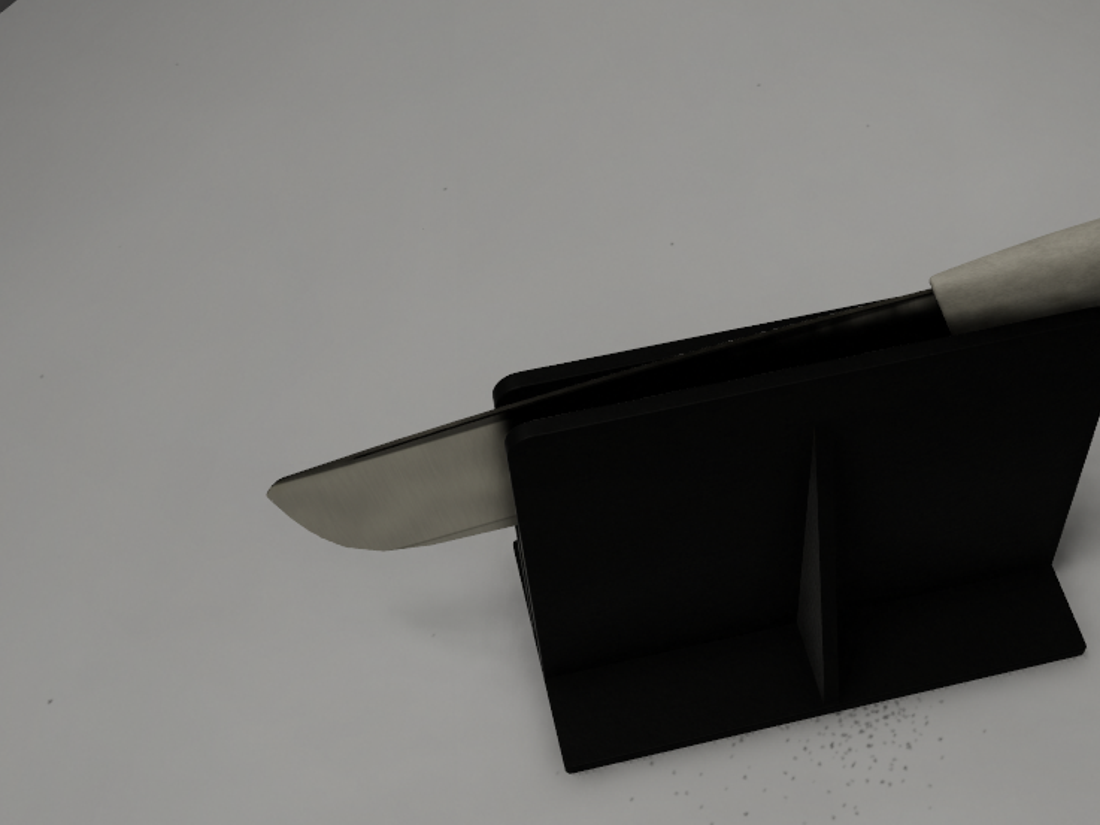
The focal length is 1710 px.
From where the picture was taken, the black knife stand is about fifty centimetres away.
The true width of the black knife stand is sixteen centimetres.
